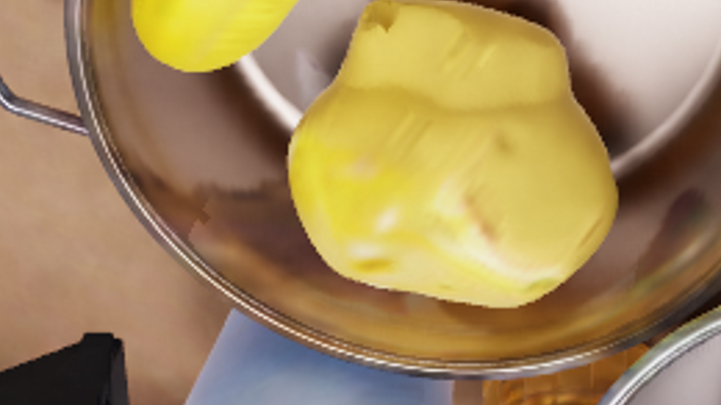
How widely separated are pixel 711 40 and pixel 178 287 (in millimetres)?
97

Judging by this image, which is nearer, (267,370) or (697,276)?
(697,276)

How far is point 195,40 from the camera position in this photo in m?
0.214

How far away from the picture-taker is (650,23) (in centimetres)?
23.0

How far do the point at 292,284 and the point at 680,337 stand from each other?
65 millimetres

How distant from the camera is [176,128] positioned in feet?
0.772

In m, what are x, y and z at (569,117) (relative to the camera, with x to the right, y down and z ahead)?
(0.028, -0.011, 0.223)

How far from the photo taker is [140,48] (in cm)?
22.8

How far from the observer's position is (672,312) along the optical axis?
219mm

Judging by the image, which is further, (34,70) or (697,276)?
(34,70)

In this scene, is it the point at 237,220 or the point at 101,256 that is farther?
the point at 101,256

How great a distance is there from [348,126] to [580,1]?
1.52 inches

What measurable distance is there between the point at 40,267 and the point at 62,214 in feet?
0.038

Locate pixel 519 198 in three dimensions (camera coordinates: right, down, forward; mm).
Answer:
(21, -1, 217)

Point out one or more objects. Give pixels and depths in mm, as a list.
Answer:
- yellow potato (489, 178): 215 mm

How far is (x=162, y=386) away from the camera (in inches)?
11.27

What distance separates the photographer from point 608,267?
0.235m

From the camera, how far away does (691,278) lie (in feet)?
0.712
